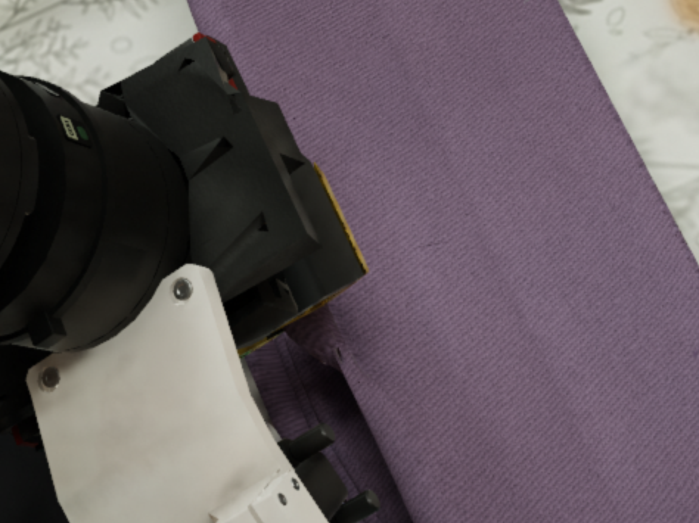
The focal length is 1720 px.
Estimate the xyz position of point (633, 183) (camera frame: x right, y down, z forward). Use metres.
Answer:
(0.090, -0.025, 0.541)

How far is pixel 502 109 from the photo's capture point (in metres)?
0.547

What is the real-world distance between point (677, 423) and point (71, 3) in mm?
238

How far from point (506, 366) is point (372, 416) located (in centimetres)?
4.8

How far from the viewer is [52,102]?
1.196 ft

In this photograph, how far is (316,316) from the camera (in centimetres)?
47.9

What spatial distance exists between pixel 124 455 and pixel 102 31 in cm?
21.7

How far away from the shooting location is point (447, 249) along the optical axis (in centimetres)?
51.4

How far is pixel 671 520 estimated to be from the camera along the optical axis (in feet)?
1.604

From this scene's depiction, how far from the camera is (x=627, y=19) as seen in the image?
22.93 inches

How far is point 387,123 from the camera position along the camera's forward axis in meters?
0.531

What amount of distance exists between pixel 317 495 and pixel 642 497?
0.146 meters

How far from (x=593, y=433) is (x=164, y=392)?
0.527ft

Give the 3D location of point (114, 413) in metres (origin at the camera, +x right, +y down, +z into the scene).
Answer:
(-0.052, 0.034, 0.388)

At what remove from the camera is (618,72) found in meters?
0.572

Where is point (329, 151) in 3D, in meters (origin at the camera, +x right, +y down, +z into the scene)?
(-0.006, -0.033, 0.516)

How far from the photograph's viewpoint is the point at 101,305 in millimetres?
377
